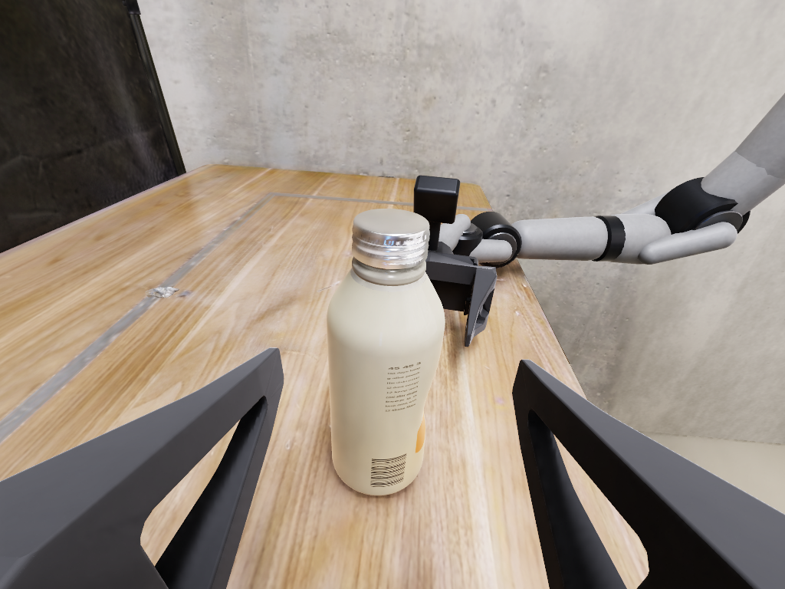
With a tolerance of 3 cm, is the gripper pointed at the bottle at (388, 305)?
Answer:
Yes.
How far are the pincers' tips from the silver bottle cap (cm)?
Answer:
6.9
In the eye-in-hand camera, how far vertically is the point at (521, 573) from the gripper's approach line (cm)? Positive means up.
Answer:
-17.3
how much left or right till im lined up with the point at (425, 343)
(Unit: cm) Count right as positive.
Answer:
1.3
teleop check: sideways distance from claw to the point at (521, 573) (cm)? Count right as positive.
Answer:
7.3
distance from fingertips to the point at (516, 353) (cm)?
Answer:
30.8
Given the gripper's current pointing direction, how far ahead of the fingertips is the point at (521, 573) (cm)?
Answer:
1.7
